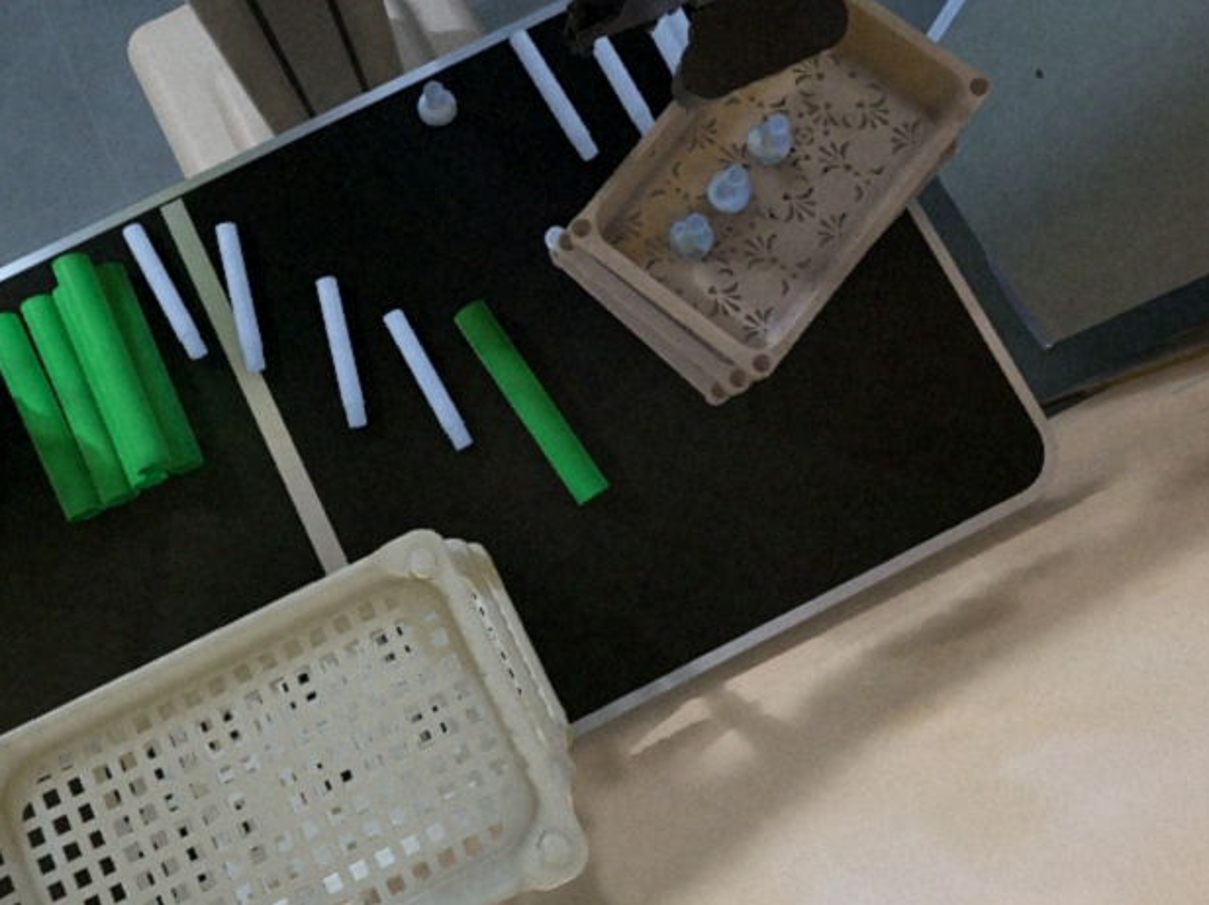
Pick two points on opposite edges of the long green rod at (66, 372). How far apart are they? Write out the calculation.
Actual span ≈ 19.6 cm
Endpoints: (34, 298), (123, 501)
Span in the image = √((123 - 34)² + (501 - 298)²) = 222 px
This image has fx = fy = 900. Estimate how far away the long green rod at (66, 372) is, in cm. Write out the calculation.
Distance from the camera = focal length · actual span / span in the image = 900 · 19.6 / 222 = 79.5 cm
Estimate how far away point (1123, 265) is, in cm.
129.8
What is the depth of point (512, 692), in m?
0.419
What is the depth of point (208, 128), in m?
1.310
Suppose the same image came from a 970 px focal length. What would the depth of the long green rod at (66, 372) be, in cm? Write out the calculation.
Distance from the camera = focal length · actual span / span in the image = 970 · 19.6 / 222 = 85.6 cm
